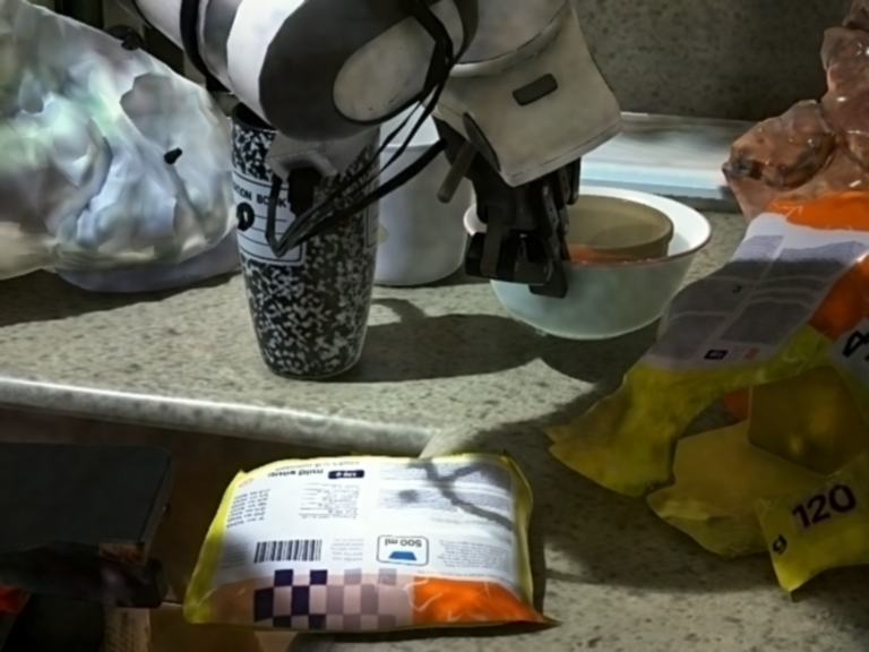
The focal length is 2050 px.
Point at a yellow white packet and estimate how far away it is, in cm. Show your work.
Position in the image: (269, 575)
Opposite edges: (200, 551), (527, 537)
Span in the image = sqrt((527 - 200)**2 + (551 - 537)**2) = 327 px
Real span ~ 15.7 cm
Depth = focal length * real span / span in the image = 2050 * 15.7 / 327 = 98.4 cm
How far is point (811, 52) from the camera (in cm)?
164.2
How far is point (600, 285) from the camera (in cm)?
116.7
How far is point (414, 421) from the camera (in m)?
1.17
